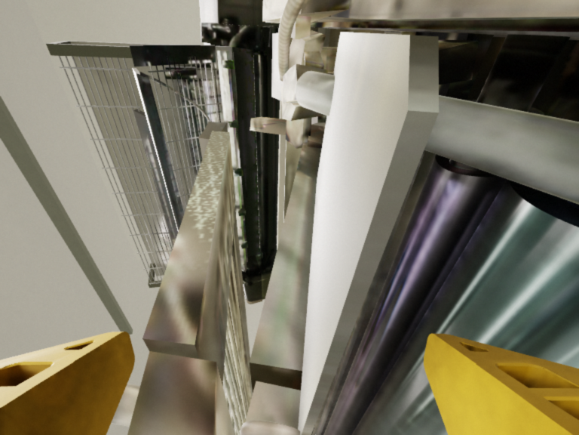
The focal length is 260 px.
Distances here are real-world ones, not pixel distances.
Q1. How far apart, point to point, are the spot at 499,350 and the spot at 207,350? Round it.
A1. 10 centimeters

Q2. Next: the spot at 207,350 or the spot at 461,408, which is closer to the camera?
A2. The spot at 461,408

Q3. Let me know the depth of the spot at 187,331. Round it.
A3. 8 centimeters

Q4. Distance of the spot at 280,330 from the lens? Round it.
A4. 9 centimeters

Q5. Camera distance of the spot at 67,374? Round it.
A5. 6 centimeters

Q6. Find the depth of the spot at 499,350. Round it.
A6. 7 centimeters

